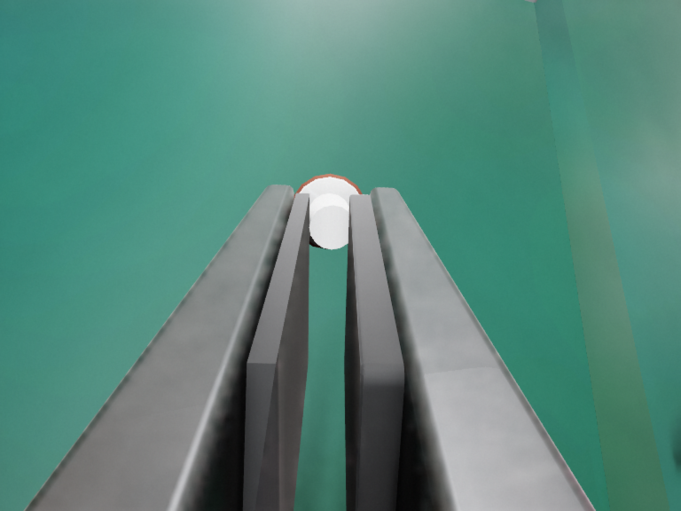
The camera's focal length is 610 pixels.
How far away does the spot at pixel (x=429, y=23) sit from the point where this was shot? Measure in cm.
41.5 centimeters
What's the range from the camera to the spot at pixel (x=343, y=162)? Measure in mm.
311 millimeters
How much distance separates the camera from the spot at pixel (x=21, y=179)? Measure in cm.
26.5 centimeters
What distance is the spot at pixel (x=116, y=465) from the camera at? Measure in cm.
3.0 centimeters
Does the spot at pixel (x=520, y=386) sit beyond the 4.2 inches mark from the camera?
yes
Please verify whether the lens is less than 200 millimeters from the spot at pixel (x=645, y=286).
no
